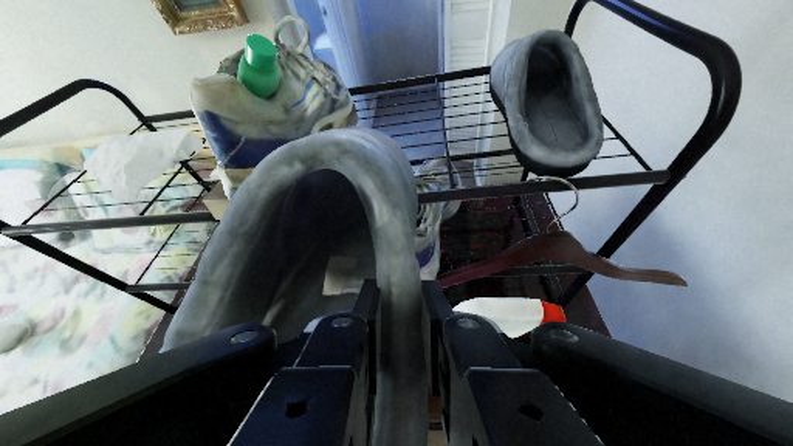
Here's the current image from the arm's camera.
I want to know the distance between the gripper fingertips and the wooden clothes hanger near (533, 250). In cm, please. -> approximately 25.9 centimeters
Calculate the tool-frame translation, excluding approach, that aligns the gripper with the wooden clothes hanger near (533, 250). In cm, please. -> right by 16.0 centimeters, then down by 1.6 centimeters
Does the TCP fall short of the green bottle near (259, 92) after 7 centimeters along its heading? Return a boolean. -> true
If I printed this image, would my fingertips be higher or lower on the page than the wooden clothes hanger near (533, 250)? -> lower
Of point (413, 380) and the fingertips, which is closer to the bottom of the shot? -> point (413, 380)
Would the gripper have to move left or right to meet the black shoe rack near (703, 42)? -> right
